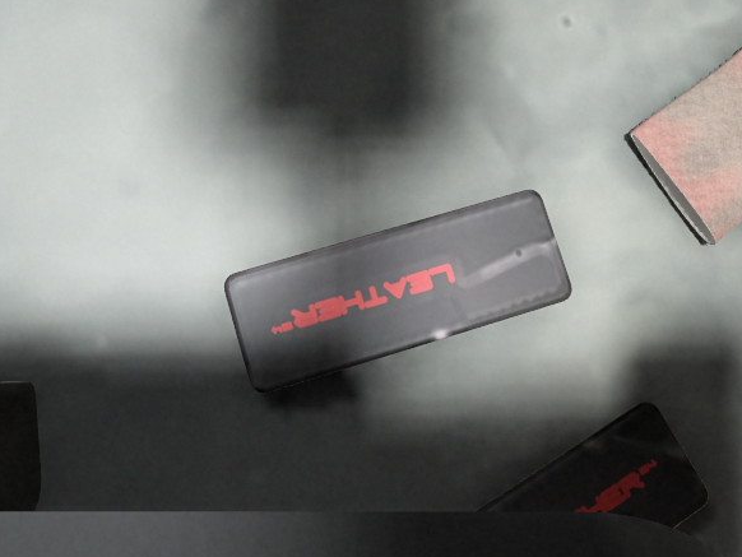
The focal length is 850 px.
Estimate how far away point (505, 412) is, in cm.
16.6
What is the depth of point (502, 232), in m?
0.168
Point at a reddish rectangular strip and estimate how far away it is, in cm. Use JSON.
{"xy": [704, 172], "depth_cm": 17.0}
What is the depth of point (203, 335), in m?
0.162
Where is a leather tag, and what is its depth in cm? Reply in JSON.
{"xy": [342, 293], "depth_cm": 16.2}
